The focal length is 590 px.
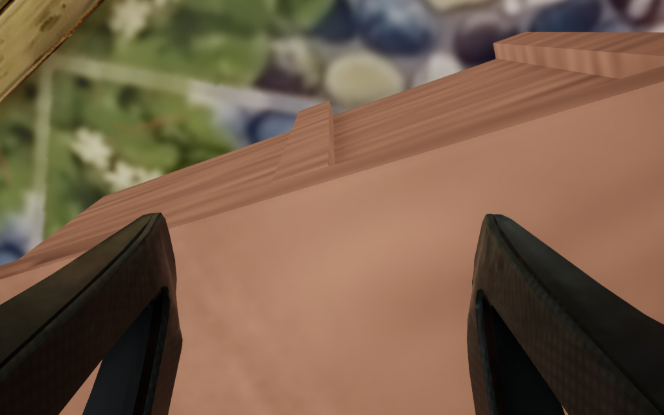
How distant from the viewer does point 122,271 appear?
0.244 ft

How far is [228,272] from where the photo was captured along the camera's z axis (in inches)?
6.22

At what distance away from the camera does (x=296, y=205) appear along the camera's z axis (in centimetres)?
15.3

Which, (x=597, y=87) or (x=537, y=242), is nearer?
(x=537, y=242)

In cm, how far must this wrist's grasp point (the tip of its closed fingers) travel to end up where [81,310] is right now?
4.2

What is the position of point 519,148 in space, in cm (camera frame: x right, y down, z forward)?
(4.7, -1.5, 14.9)

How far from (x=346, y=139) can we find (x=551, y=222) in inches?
5.10

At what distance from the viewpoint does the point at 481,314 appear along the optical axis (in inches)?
3.56

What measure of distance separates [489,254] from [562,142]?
0.244 feet

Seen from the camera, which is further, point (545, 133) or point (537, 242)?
point (545, 133)

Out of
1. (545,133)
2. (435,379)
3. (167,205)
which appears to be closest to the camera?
(545,133)

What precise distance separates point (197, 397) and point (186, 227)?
51 millimetres

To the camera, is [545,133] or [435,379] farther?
[435,379]

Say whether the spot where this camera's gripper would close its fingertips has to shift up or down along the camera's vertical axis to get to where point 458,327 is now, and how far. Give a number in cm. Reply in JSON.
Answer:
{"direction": "down", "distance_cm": 2.6}

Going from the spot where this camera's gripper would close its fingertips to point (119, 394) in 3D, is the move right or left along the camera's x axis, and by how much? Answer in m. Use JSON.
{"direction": "left", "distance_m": 0.028}

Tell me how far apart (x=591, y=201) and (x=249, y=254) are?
0.09 meters

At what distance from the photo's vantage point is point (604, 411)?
52 millimetres

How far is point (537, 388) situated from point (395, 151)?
0.09 metres

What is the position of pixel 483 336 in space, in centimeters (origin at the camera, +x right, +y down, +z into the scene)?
(2.3, 1.9, 8.9)

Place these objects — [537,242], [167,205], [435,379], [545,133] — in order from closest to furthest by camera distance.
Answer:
1. [537,242]
2. [545,133]
3. [435,379]
4. [167,205]

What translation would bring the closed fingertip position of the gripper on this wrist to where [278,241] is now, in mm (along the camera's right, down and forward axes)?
(-12, 2, 58)

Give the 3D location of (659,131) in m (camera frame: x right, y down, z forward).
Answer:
(0.082, -0.019, 0.148)

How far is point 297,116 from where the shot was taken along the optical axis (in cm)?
33.7

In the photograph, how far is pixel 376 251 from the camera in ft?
0.51

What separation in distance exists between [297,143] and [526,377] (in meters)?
0.17

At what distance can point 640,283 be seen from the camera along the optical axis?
0.16 meters

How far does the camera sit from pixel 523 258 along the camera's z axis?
7.8 cm
